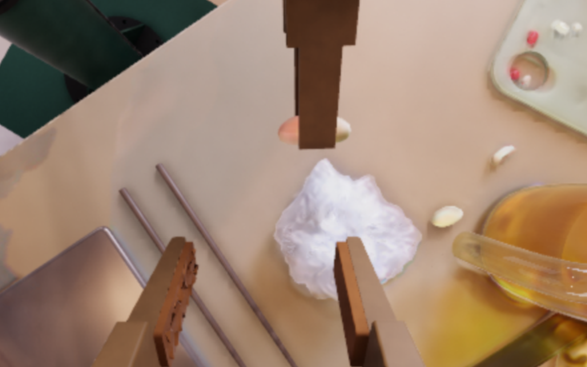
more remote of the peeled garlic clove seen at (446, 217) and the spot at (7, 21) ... the spot at (7, 21)
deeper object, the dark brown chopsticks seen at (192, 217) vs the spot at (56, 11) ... the spot at (56, 11)
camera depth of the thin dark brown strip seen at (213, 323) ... 29.7 cm
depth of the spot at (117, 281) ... 29.5 cm
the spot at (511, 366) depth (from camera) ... 26.0 cm
